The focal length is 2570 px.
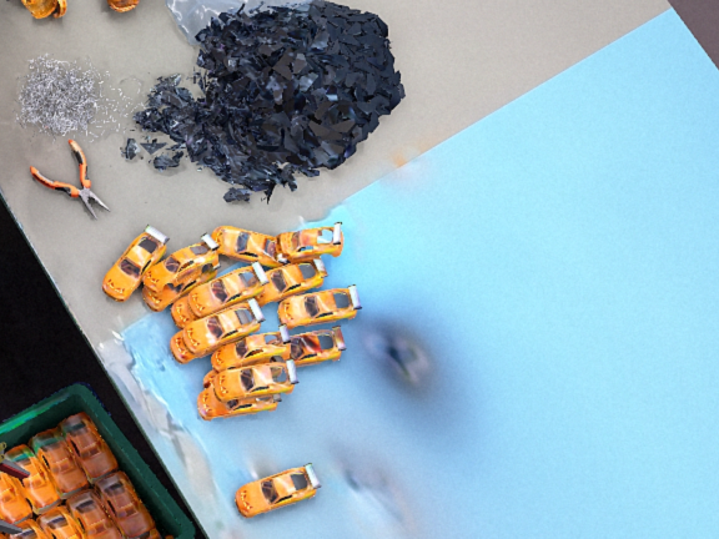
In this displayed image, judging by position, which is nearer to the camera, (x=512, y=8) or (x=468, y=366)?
(x=468, y=366)

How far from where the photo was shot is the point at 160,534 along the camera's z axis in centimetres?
439.0

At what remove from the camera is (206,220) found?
4.310m

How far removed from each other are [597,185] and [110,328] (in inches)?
34.49

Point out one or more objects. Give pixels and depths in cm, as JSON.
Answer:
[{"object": "toy car shell", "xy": [96, 462], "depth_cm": 435.4}]

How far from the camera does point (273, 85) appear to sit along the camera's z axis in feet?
14.329

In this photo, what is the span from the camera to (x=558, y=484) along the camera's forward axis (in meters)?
4.170

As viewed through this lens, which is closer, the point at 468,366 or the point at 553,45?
the point at 468,366

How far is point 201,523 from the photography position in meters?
4.080

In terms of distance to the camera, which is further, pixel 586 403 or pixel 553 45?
pixel 553 45

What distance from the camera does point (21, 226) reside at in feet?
14.010

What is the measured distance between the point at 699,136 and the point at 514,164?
334 mm

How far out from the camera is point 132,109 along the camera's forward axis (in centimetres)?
438.6

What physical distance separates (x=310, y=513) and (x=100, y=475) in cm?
43.6

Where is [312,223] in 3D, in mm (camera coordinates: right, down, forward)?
(-79, -77, 4327)

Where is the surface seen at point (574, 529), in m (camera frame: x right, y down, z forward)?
(0.347, 0.419, 4.140)

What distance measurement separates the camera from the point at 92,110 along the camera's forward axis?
172.24 inches

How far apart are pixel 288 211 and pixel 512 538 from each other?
2.218ft
